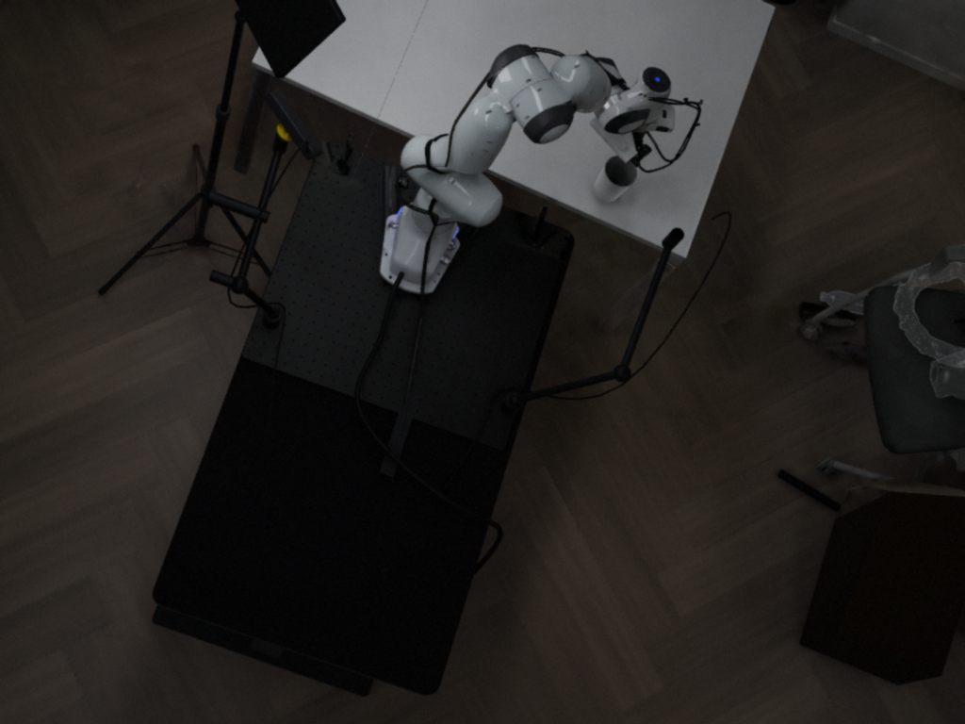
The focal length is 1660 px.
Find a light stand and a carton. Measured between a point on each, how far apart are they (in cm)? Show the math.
Light stand: pixel (219, 138), depth ≈ 398.4 cm
Carton: pixel (888, 558), depth ≈ 448.7 cm
Offset in the image plane ≈ 203.5 cm
Depth offset = 448.7 - 398.4 = 50.3 cm
Distance = √(offset in the image plane² + depth offset²) = √(203.5² + 50.3²) = 209.6 cm
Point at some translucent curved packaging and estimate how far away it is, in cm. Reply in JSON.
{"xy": [938, 349], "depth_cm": 458.8}
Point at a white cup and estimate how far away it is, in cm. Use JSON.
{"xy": [624, 174], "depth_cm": 417.8}
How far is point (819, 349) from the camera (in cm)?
505.4
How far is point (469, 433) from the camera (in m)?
3.92
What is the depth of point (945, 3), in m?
5.08
